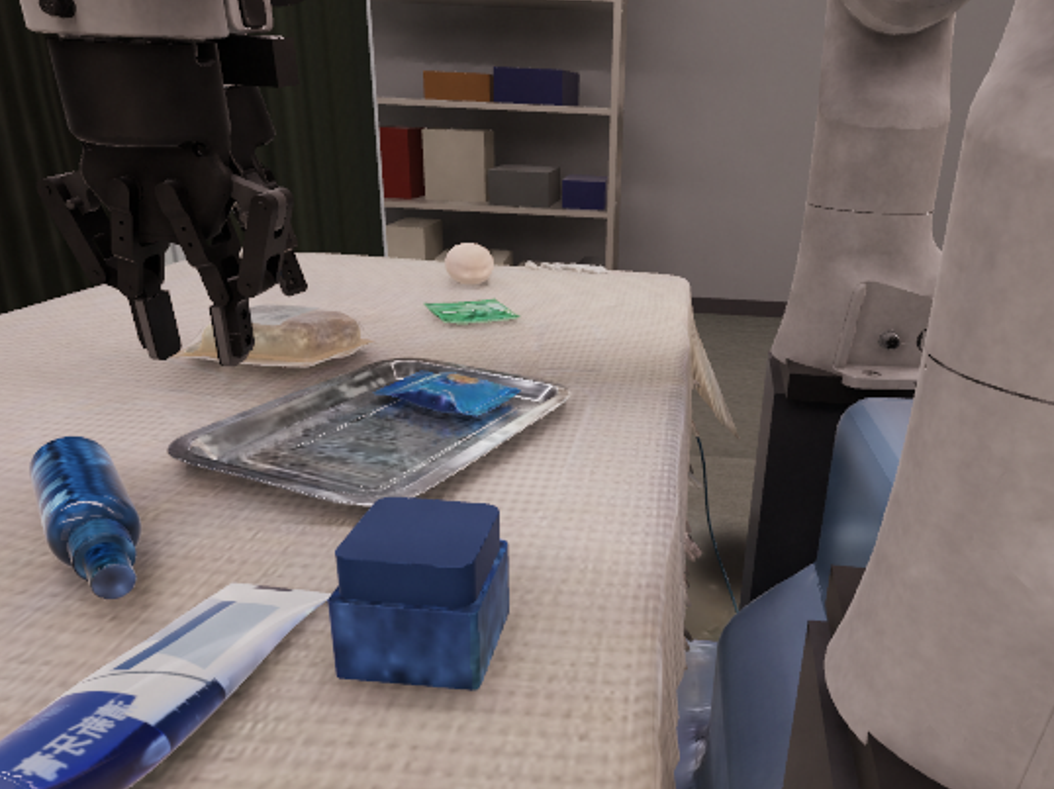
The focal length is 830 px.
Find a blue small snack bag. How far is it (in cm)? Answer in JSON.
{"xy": [426, 384], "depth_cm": 64.7}
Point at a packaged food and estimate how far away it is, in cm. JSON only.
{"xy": [316, 331], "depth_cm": 72.8}
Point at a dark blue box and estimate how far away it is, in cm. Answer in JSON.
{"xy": [430, 633], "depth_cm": 34.0}
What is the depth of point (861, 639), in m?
0.319
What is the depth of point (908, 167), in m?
0.676
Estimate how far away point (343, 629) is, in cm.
34.3
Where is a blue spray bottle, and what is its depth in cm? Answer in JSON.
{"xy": [95, 496], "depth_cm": 41.1}
